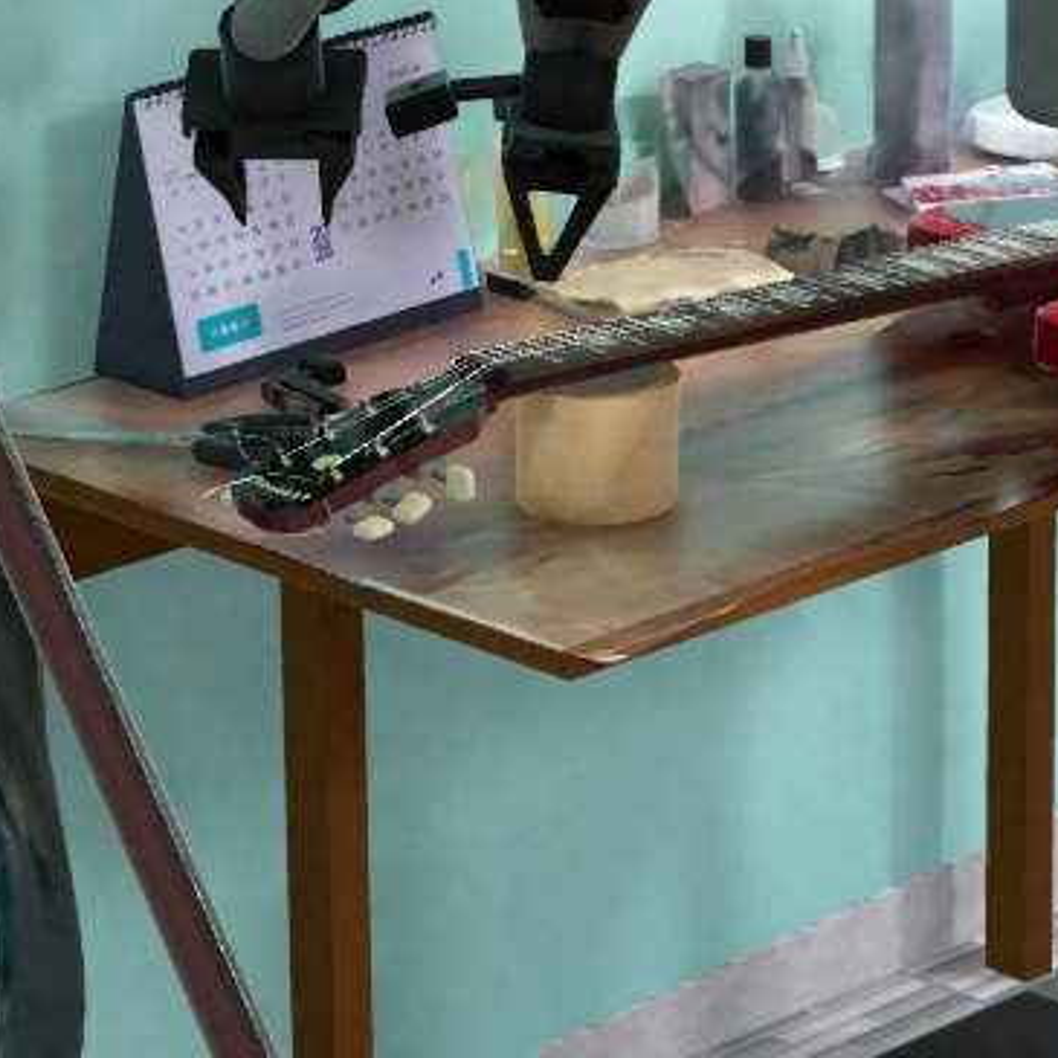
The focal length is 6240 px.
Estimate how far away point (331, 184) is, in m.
3.551
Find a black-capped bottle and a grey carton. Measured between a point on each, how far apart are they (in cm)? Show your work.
Black-capped bottle: at (769, 172), depth: about 410.5 cm
Grey carton: at (700, 146), depth: about 407.4 cm
Offset in the image plane: about 5.0 cm
Depth offset = 410.5 - 407.4 = 3.1 cm
Distance = sqrt(offset in the image plane^2 + depth offset^2) = sqrt(5.0^2 + 3.1^2) = 5.9 cm
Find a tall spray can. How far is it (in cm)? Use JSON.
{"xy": [917, 39], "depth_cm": 411.6}
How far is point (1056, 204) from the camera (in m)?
3.896
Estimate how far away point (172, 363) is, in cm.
373.0
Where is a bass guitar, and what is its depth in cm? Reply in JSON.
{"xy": [207, 981], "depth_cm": 300.5}
